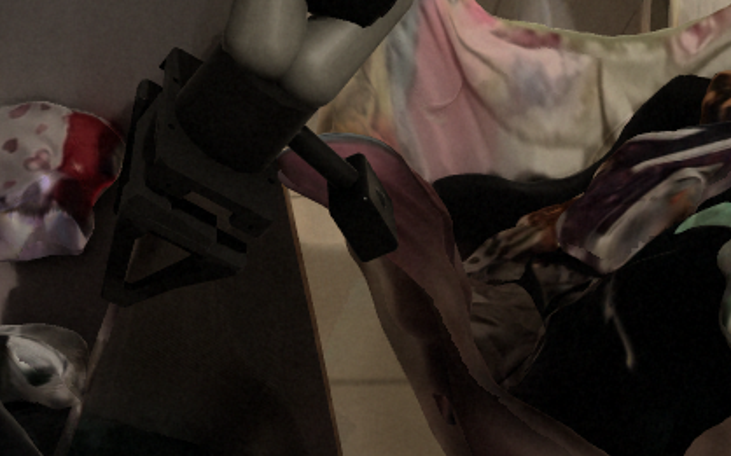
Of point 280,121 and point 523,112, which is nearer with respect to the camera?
point 280,121

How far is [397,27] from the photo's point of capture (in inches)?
48.38

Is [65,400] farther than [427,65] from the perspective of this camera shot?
No

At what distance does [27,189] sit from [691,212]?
21.89 inches

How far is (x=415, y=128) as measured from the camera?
4.184 feet

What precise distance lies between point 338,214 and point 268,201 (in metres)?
0.045

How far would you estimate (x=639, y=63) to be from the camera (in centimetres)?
130.4

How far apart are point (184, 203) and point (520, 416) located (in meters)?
0.386

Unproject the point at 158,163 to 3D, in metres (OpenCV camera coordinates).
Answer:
(-0.094, -0.029, 0.533)

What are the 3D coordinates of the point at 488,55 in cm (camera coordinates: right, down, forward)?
(13.4, -18.8, 126.9)

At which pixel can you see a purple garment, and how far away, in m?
(639, 210), 1.005 m

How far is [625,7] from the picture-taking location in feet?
5.563

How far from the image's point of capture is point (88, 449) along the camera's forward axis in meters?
1.028

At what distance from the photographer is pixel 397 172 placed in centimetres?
82.5

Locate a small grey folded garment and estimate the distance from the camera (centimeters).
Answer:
(30, 376), 63.9 centimeters

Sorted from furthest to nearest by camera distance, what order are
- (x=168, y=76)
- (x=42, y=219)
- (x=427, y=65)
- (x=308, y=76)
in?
(x=427, y=65) → (x=42, y=219) → (x=168, y=76) → (x=308, y=76)

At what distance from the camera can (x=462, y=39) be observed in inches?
50.01

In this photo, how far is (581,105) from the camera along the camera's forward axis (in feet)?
4.346

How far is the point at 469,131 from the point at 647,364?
0.477 meters
